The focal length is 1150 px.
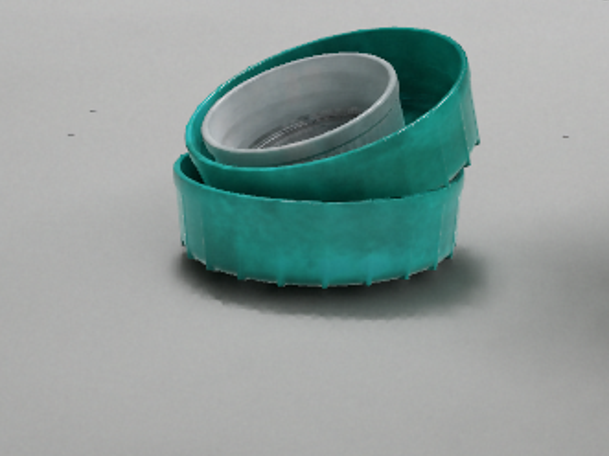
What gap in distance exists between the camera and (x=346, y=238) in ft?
0.48

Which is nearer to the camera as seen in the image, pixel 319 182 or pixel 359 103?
pixel 319 182

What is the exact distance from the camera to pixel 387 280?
0.15 m

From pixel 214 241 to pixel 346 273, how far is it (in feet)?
0.06

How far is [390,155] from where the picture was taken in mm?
146

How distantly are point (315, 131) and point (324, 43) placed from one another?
0.01m

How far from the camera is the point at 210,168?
0.15 m

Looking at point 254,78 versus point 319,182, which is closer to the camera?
point 319,182

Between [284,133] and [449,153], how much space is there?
0.03m

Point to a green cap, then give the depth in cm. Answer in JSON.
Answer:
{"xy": [234, 221], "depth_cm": 15.0}

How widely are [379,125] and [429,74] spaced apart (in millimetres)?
23

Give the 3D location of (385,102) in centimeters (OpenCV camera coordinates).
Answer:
(1.1, -1.7, 15.3)

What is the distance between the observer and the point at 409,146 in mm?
147

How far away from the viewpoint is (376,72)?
165 millimetres

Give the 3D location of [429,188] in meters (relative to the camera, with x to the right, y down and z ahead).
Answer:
(0.016, -0.005, 0.151)

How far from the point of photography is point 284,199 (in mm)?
149

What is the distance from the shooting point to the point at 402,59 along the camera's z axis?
0.18 m
